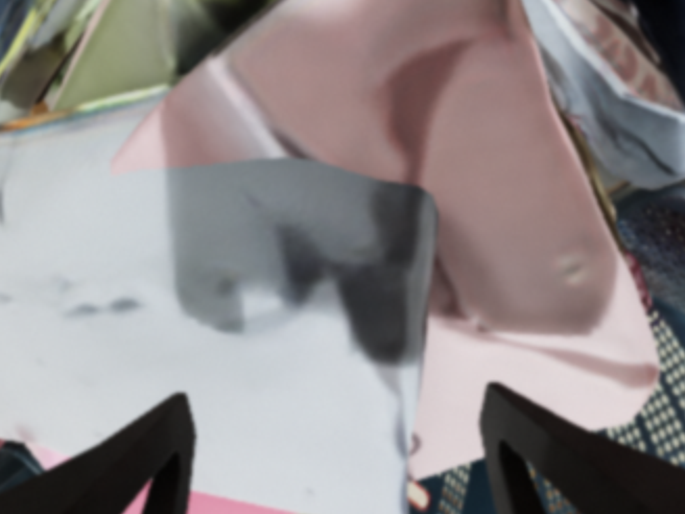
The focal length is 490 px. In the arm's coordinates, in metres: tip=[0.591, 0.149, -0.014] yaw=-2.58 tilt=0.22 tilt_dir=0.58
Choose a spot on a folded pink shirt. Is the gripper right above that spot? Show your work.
Folded pink shirt: at (452, 28)
Where the gripper would land: (349, 368)
Offset right in the image ≈ 0.021 m
Offset up in the image ≈ 0.086 m
Image right, in the arm's axes = (cos(yaw), sin(yaw)) = (cos(-2.58), sin(-2.58)) = (-0.846, -0.533)
Image up, in the arm's axes = (-sin(yaw), cos(yaw)) = (0.533, -0.846)
Move = offset right × image right + offset up × image up = 0.021 × (-0.846, -0.533) + 0.086 × (0.533, -0.846) = (0.028, -0.084) m
New position = tip + move = (0.591, 0.149) + (0.028, -0.084) = (0.619, 0.065) m
Distance to move = √(0.028² + (-0.084)²) = 0.089 m
Lined up (within 0.02 m)? 0.089 ≥ 0.02, so no
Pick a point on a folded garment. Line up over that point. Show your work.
Folded garment: at (51, 343)
Where the gripper would land: (349, 368)
Offset right in the image ≈ -0.116 m
Offset up in the image ≈ -0.013 m (measured in the arm's xy plane; from this camera angle, the point appears above the landing spot)
Image right, in the arm's axes = (cos(yaw), sin(yaw)) = (cos(-2.58), sin(-2.58)) = (-0.846, -0.533)
Image up, in the arm's axes = (-sin(yaw), cos(yaw)) = (0.533, -0.846)
Move = offset right × image right + offset up × image up = -0.116 × (-0.846, -0.533) + (-0.013) × (0.533, -0.846) = (0.091, 0.073) m
New position = tip + move = (0.591, 0.149) + (0.091, 0.073) = (0.682, 0.222) m
Distance to move = √(0.091² + 0.073²) = 0.117 m
Lined up before the move (within 0.02 m)? 0.117 ≥ 0.02, so no
